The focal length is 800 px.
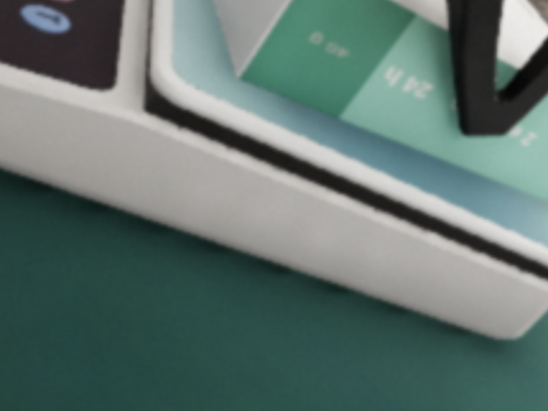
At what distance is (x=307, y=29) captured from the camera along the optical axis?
19.4cm

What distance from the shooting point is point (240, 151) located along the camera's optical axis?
198 millimetres

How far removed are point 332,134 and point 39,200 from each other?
70 mm

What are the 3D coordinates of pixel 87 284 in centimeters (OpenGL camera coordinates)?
(-3.8, -1.7, -18.5)

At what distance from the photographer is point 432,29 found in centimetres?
20.0

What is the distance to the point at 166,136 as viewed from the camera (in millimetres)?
189

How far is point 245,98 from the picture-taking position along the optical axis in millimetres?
196

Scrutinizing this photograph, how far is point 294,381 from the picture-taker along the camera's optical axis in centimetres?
19.5

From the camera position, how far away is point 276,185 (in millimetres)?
201

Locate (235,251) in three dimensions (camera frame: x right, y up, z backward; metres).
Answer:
(-0.009, -0.012, -0.220)

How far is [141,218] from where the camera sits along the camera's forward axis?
0.210 meters

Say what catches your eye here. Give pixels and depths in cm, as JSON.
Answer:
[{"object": "digital scale", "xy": [110, 39], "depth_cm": 20.5}]
